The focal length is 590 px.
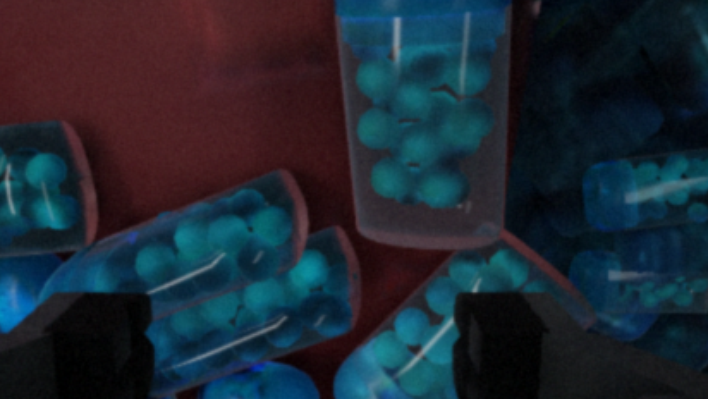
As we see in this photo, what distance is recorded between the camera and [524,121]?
33.4 cm

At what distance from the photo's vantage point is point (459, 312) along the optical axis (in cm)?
9.7

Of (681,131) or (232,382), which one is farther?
(681,131)

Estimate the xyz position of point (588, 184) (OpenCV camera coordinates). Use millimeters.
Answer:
(117, -8, 302)

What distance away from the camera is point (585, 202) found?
12.16 inches

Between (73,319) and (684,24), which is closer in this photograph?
(73,319)

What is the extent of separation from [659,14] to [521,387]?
9.18 inches

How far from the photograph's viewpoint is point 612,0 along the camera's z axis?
0.905 feet

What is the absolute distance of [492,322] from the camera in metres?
0.086

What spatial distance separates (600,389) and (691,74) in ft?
0.794

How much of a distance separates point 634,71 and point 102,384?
30.9 cm

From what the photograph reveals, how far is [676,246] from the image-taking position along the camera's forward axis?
12.11 inches

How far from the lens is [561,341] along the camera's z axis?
8.0cm

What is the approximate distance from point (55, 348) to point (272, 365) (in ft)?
0.330

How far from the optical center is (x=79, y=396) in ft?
0.272

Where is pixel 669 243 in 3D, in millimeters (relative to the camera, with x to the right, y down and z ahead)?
(159, 21, 308)

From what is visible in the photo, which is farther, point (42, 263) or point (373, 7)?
point (42, 263)
